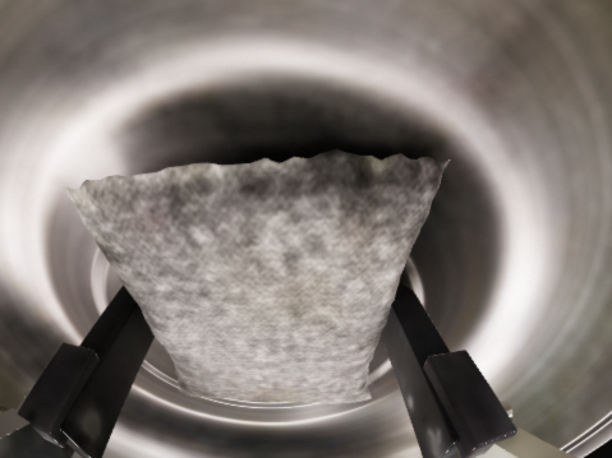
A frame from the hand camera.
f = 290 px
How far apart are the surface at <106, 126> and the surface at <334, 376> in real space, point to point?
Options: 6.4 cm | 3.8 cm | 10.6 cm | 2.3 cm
10.6 cm
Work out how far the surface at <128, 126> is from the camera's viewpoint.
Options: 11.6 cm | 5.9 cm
5.9 cm
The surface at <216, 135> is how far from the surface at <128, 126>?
2.4 cm.
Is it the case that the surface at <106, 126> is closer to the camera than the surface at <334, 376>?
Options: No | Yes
Yes
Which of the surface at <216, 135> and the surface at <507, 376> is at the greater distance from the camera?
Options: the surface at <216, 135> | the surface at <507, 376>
the surface at <507, 376>
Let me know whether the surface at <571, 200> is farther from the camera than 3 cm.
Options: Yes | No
Yes
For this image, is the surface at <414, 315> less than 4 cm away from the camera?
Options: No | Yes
No
